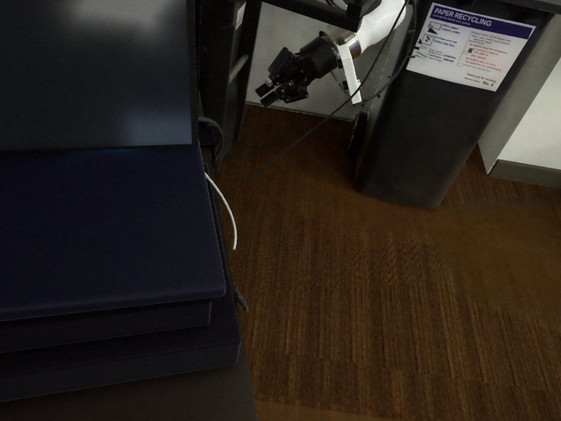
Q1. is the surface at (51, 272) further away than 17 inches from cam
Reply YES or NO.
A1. YES.

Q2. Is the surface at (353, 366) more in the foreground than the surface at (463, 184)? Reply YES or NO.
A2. YES.

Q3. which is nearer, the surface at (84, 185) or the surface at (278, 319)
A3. The surface at (84, 185).

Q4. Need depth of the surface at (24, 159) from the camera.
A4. 27.8 inches.

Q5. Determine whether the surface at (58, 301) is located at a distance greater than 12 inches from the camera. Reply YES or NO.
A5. YES.

